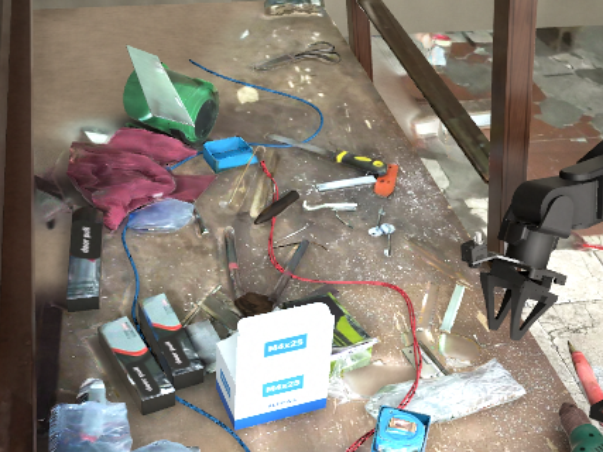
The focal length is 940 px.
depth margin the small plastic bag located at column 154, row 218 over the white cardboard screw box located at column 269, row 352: 0.39 m
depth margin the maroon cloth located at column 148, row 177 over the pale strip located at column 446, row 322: 0.23 m
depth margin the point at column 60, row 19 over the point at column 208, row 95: 0.46 m
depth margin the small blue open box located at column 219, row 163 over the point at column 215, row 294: 0.27 m
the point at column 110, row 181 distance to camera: 1.57 m
